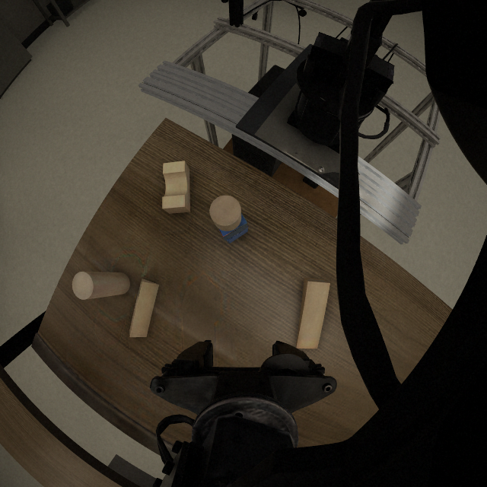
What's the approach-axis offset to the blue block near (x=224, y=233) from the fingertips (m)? The approach depth from the fingertips to the blue block near (x=224, y=233) is about 0.061 m.
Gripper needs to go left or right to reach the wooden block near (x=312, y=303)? To bring the tool in line with the wooden block near (x=312, y=303), nudge it right.
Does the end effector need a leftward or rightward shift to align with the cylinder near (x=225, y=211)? To bring the tool in line with the cylinder near (x=225, y=211), nudge it left.
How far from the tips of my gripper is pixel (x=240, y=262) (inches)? Measured at the fingertips, my distance to pixel (x=240, y=262) is 5.7 in.
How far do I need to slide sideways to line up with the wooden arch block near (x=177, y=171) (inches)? With respect to the gripper tips, the lateral displacement of the wooden arch block near (x=177, y=171) is 3.2 in left.
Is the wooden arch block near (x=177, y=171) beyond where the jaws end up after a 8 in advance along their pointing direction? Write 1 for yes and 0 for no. 0
